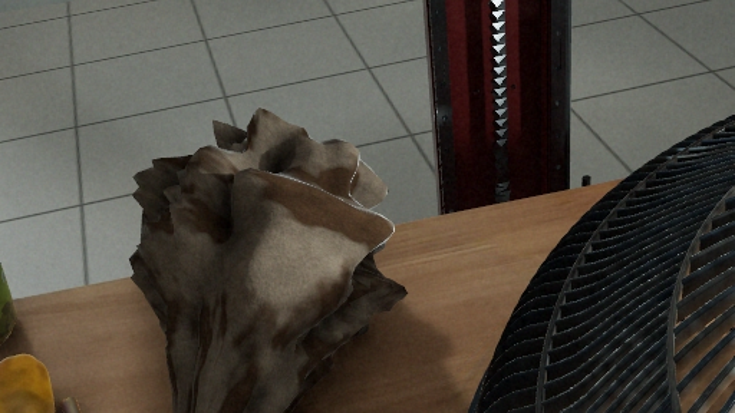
For this image, determine the depth of point (510,49).
Options: 667 mm | 410 mm | 1764 mm | 1085 mm
Answer: 1085 mm
For this image, determine the depth of the crumpled cloth rag at (293,278).
Options: 194 mm | 89 mm | 924 mm | 424 mm
Answer: 424 mm
For this image, determine the depth of point (513,304).
Options: 511 mm | 867 mm | 301 mm | 178 mm
Answer: 511 mm
For this image, determine the depth of point (277,131).
Options: 465 mm | 238 mm
Answer: 465 mm
